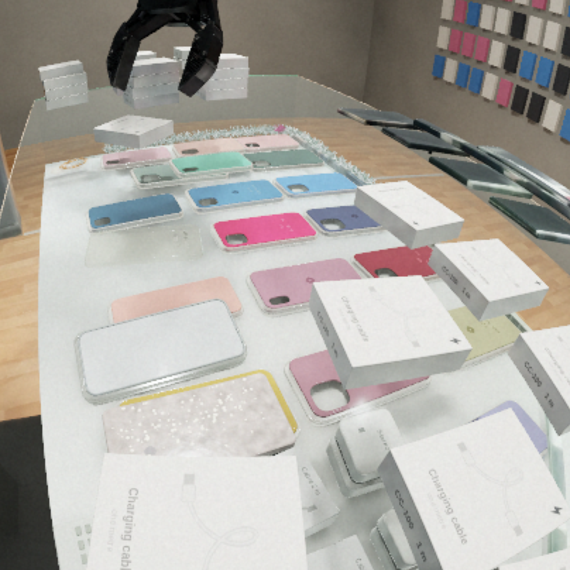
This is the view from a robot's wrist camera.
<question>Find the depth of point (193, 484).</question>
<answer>14 cm</answer>
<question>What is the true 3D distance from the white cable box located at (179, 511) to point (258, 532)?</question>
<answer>3 cm</answer>
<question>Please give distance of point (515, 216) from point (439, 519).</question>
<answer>34 cm</answer>
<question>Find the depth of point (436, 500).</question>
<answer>15 cm</answer>
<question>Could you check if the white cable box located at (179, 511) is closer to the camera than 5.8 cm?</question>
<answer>No</answer>
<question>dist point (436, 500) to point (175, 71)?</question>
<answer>68 cm</answer>
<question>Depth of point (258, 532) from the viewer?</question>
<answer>13 cm</answer>
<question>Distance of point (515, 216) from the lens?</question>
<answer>39 cm</answer>
